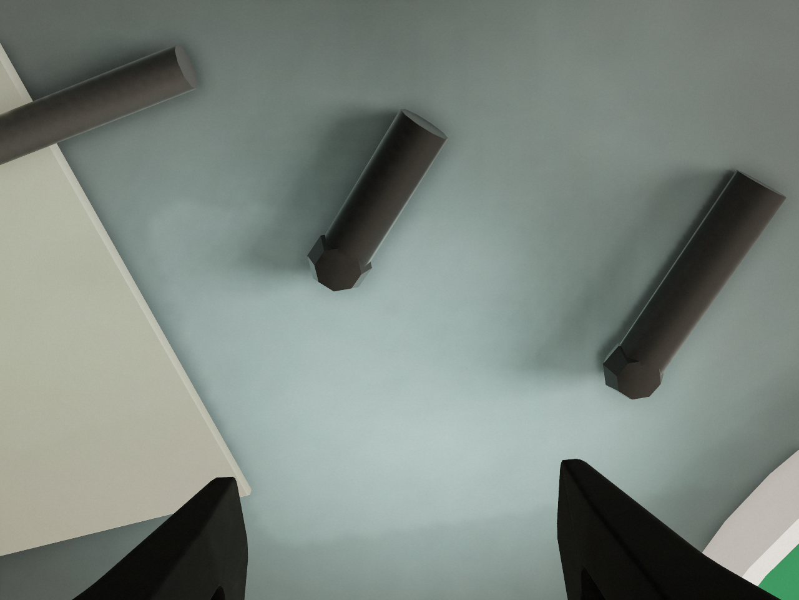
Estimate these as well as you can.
> Give an estimate of the overall length of the dark bolt at <386, 167>.
About 2 inches, I think.
> Find the distance between the dark grey rod at <68, 117> and the camera.
Maybe 9 inches.
